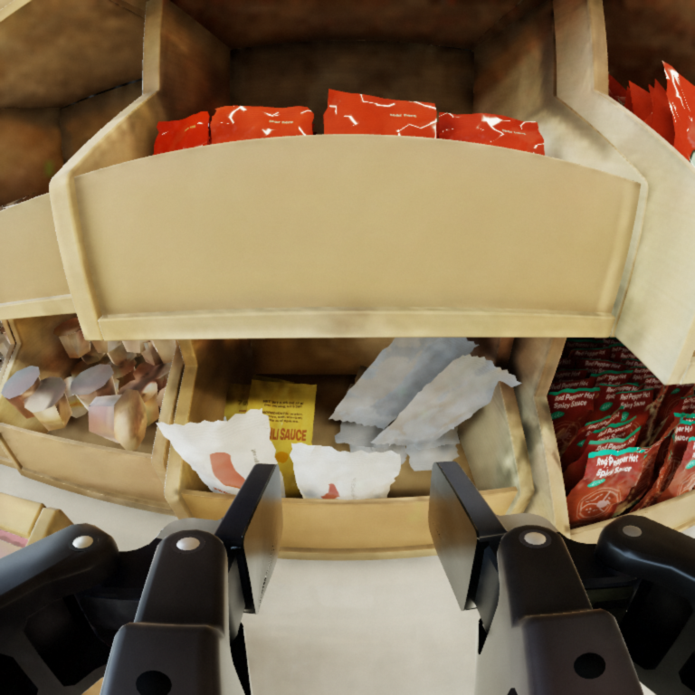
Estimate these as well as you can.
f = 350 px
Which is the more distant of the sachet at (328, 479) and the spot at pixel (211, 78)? The spot at pixel (211, 78).
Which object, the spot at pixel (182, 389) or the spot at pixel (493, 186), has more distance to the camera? The spot at pixel (182, 389).
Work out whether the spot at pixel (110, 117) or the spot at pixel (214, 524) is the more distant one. The spot at pixel (110, 117).
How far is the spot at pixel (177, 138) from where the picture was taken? Approx. 9.6 cm.
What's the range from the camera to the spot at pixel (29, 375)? Approx. 16.5 cm.
